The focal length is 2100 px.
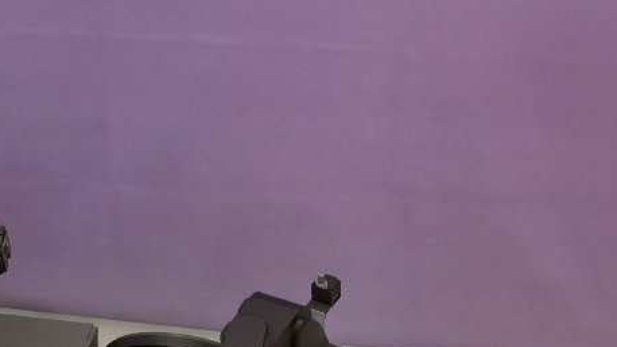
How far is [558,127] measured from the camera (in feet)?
7.413

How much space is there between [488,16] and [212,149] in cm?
34.4

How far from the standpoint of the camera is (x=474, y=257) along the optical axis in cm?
236.6

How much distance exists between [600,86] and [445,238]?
25.9 cm

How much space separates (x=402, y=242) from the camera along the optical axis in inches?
93.07

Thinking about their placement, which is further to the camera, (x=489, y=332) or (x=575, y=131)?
(x=489, y=332)

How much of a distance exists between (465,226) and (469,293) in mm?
98

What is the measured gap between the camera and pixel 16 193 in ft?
7.799

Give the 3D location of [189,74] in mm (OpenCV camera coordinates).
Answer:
(-129, -107, 2263)

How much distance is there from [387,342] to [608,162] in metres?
0.368

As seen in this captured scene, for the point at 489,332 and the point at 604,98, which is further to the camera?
the point at 489,332

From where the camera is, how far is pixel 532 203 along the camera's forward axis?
2314 millimetres

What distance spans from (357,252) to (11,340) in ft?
2.713

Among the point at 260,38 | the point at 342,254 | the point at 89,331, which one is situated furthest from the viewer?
the point at 342,254

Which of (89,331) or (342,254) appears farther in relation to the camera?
(342,254)

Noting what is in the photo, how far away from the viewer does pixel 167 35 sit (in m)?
2.239

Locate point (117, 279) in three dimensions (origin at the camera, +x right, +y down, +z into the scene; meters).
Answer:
(-0.222, 0.123, 2.443)

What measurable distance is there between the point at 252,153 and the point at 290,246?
0.441 ft

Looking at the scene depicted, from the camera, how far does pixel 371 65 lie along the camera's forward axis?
223.9 cm

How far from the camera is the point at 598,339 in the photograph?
2421 millimetres

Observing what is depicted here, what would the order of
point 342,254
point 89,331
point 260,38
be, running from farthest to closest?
point 342,254
point 260,38
point 89,331

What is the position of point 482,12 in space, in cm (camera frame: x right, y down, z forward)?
(18.3, -16.9, 219.9)

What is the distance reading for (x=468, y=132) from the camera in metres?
2.272
